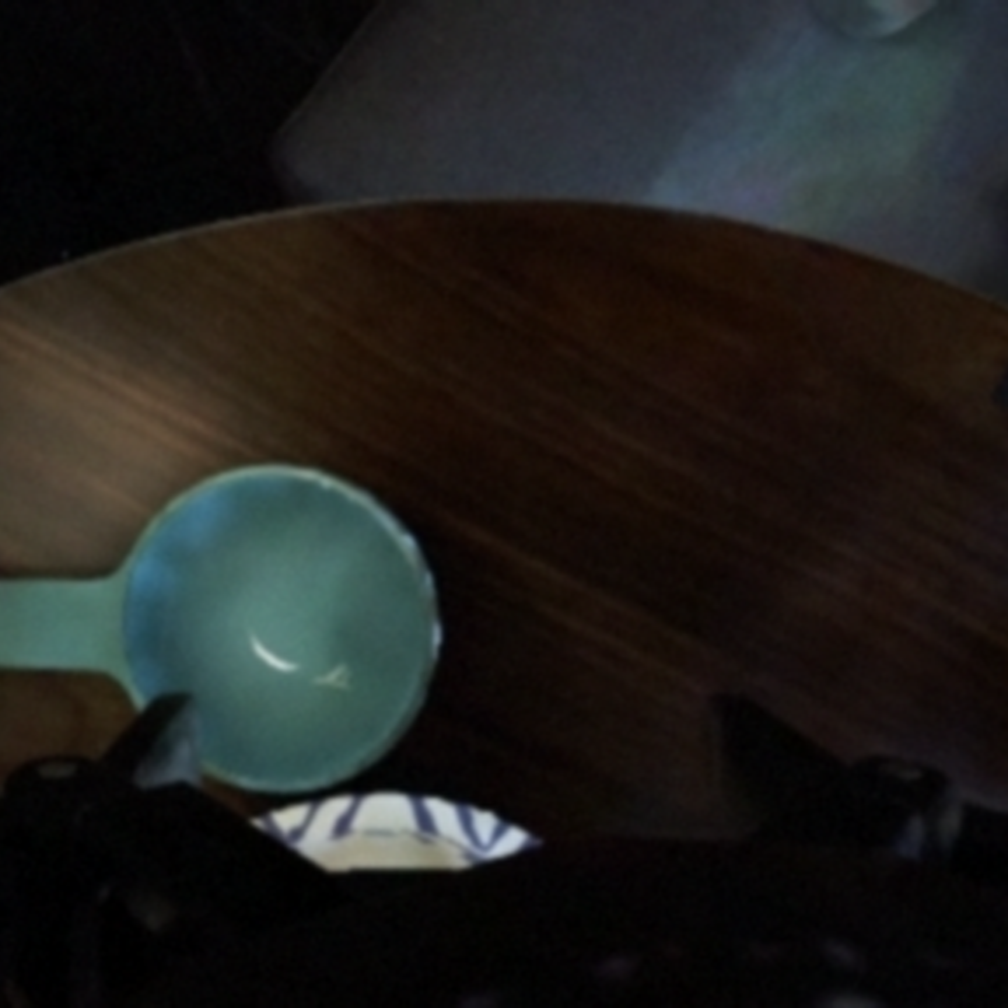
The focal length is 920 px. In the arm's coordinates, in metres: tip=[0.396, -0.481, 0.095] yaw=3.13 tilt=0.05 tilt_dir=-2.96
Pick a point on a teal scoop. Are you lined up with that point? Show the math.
Teal scoop: at (271, 635)
Spot straight below the gripper: (409, 638)
Offset right in the picture ≈ -0.038 m
Offset up in the picture ≈ -0.001 m
Picture right, in the arm's axes = (cos(yaw), sin(yaw)) = (cos(3.13), sin(3.13)) = (-1.000, 0.012)
Picture up, in the arm's axes = (-sin(yaw), cos(yaw)) = (-0.012, -1.000)
Move = offset right * picture right + offset up * picture up = -0.038 * (-1.000, 0.012) + (-0.001) * (-0.012, -1.000) = (0.038, 0.001) m
Goal = tip + move = (0.396, -0.481) + (0.038, 0.001) = (0.434, -0.480) m
Length of the move = sqrt(0.038^2 + 0.001^2) = 0.038 m
Lined up (within 0.02 m)? 0.038 >= 0.02, so no
